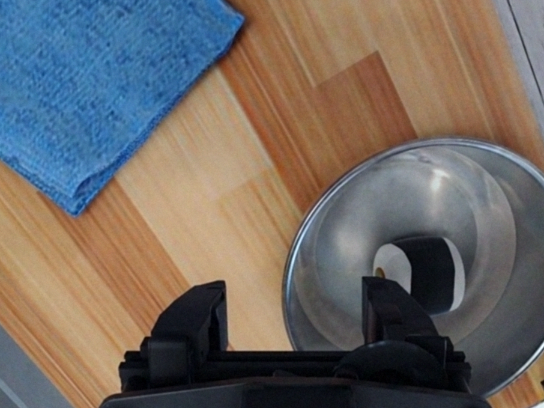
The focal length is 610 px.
<question>Forward distance along the tool axis, fingertips to pixel (161, 19) in centimetres?</question>
<answer>about 5.0 centimetres</answer>
<question>What is the depth gap between the gripper fingertips and pixel (143, 31), along the approach direction only in centimetres?</question>
<answer>about 4.9 centimetres</answer>
<question>Pixel (161, 19) - up or down from the gripper axis in the wrist image?</question>
<answer>up</answer>
<question>How far sideways must you move the gripper to be aligned with pixel (143, 31) in centimetres?</question>
<answer>left by 5.7 centimetres</answer>
<question>How far do I need to slide sideways to line up with pixel (161, 19) in centimetres?</question>
<answer>left by 5.1 centimetres</answer>
